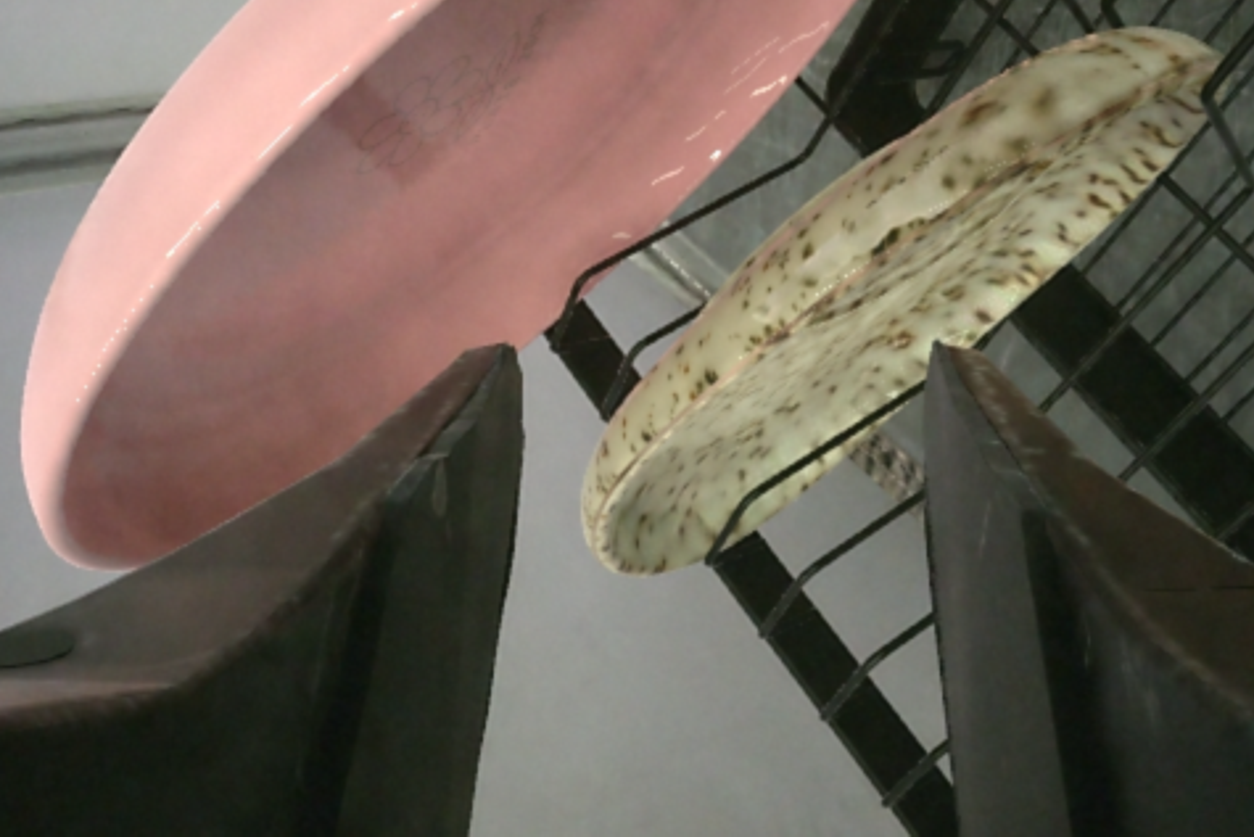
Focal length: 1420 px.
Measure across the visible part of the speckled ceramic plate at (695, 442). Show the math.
Actual size ≈ 13.4 cm
Edges: (581, 520), (1187, 34)
Size in pixels = √((1187 - 581)² + (520 - 34)²) = 777 px
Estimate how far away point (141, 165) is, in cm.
17.3
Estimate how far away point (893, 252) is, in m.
0.207
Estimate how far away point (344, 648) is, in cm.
9.1
